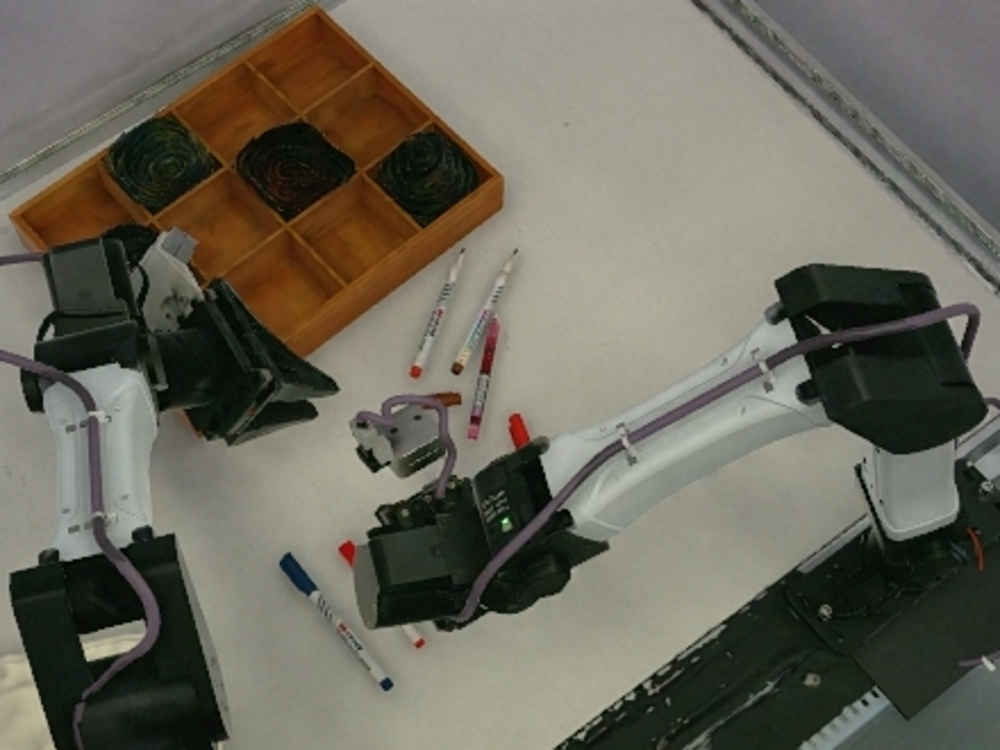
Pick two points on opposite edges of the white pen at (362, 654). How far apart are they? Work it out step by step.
Actual size ≈ 10.1 cm
Edges: (313, 592), (390, 689)
Size in pixels = √((390 − 313)² + (689 − 592)²) = 124 px
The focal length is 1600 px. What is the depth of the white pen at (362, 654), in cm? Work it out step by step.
Depth = focal length × actual size ÷ size in pixels = 1600 × 10.1 ÷ 124 = 130.3 cm
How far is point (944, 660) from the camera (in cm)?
125.6
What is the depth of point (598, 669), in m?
1.26
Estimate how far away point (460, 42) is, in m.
1.53
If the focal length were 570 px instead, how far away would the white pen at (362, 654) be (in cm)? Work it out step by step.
Depth = focal length × actual size ÷ size in pixels = 570 × 10.1 ÷ 124 = 46.4 cm
